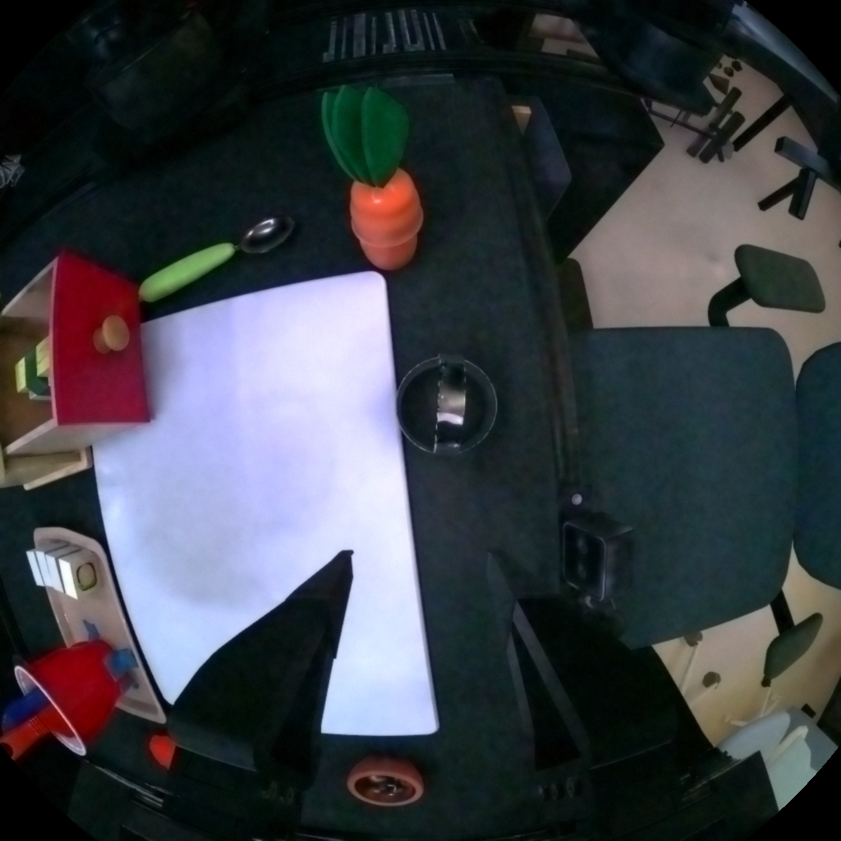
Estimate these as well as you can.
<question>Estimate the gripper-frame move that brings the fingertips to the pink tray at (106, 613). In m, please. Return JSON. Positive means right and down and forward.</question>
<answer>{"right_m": -0.311, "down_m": 0.183, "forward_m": 0.023}</answer>
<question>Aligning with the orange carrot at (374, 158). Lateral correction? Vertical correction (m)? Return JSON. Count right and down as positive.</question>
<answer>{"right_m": -0.019, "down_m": -0.131}</answer>
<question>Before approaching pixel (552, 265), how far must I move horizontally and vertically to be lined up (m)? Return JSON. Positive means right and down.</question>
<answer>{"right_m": 0.094, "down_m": -0.075}</answer>
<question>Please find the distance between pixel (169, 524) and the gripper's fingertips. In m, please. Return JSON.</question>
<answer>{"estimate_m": 0.224}</answer>
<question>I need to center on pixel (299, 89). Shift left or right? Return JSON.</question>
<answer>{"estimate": "left"}</answer>
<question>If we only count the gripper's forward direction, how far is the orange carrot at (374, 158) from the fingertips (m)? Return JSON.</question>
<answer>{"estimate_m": 0.091}</answer>
